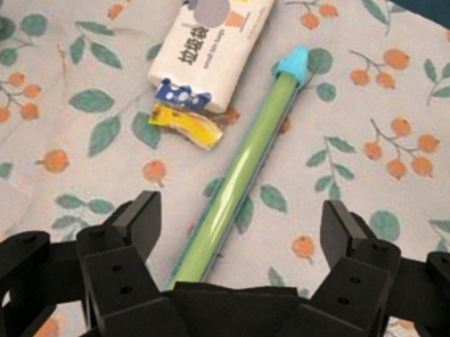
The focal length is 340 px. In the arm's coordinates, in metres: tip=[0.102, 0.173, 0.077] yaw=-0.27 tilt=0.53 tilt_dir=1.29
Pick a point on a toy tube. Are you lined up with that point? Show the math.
Toy tube: pixel (220, 220)
Where the gripper would land: (239, 235)
Gap right in the image ≈ -0.018 m
Gap up in the image ≈ 0.010 m
Image right, in the arm's axes = (cos(yaw), sin(yaw)) = (cos(-0.27), sin(-0.27)) = (0.964, -0.267)
Image up, in the arm's axes = (-sin(yaw), cos(yaw)) = (0.267, 0.964)
Move = gap right · image right + gap up · image up = -0.018 · (0.964, -0.267) + 0.010 · (0.267, 0.964) = (-0.015, 0.014) m
Target = tip + move = (0.102, 0.173) + (-0.015, 0.014) = (0.087, 0.187) m
Length of the move = √((-0.015)² + 0.014²) = 0.021 m
Lined up (within 0.02 m)? 0.021 ≥ 0.02, so no
